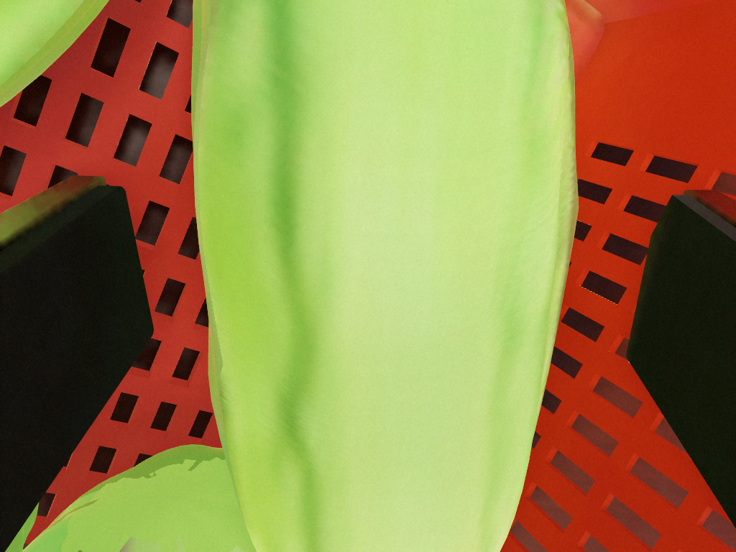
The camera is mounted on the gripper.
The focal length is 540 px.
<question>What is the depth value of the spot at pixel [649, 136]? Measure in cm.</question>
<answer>9.4 centimetres</answer>
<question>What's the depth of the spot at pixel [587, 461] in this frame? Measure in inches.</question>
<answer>3.5 inches</answer>
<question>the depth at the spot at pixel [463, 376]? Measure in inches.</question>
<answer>2.4 inches</answer>
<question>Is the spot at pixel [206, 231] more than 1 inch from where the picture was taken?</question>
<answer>yes</answer>
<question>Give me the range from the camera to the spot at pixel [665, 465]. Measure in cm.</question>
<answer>8.0 centimetres</answer>
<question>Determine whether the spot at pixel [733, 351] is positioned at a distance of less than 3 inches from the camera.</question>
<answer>yes</answer>
